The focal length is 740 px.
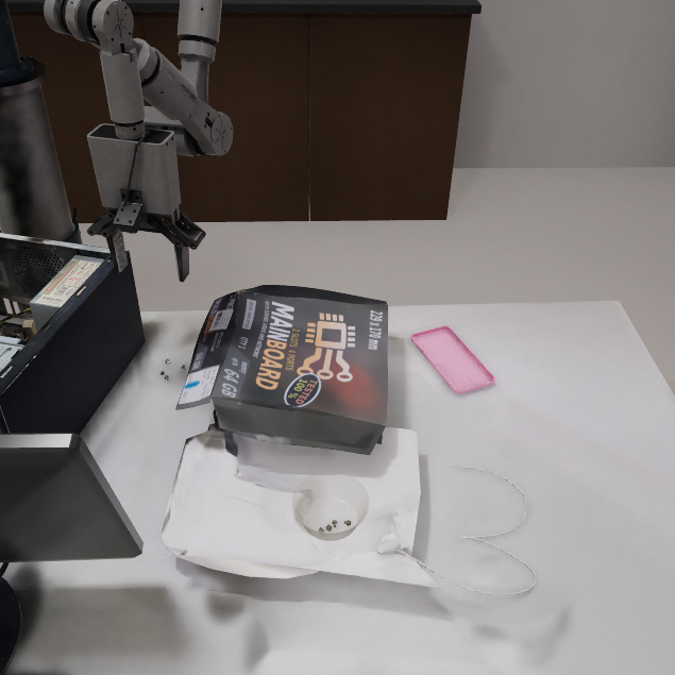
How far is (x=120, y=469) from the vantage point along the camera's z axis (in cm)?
105.3

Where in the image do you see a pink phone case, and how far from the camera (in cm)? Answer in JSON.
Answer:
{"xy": [443, 344], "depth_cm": 129.0}

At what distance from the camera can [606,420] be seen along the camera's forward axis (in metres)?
1.151

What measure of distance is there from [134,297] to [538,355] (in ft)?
2.262

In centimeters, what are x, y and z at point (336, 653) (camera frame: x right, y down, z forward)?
(-0.1, 36.0, 84.2)

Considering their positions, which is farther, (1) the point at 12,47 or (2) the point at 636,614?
(1) the point at 12,47

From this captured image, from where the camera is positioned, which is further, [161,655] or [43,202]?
[43,202]

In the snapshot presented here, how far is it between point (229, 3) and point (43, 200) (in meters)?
1.548

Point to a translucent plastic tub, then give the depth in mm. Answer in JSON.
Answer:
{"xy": [346, 492], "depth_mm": 953}

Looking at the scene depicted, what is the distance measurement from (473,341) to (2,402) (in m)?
0.765

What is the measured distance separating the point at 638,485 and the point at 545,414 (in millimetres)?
174

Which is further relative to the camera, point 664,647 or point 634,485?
point 634,485

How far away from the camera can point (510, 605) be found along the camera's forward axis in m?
0.894

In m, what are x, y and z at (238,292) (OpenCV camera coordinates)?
(-0.159, -0.072, 1.185)

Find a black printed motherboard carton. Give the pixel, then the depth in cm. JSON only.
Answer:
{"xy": [294, 364], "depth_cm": 106.6}

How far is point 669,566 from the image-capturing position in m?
0.943

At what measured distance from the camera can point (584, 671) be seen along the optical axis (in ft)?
2.727

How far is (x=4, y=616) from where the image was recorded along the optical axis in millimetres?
856

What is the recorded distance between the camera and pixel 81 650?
2.755 feet

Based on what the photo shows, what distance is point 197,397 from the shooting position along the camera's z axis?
3.276 ft
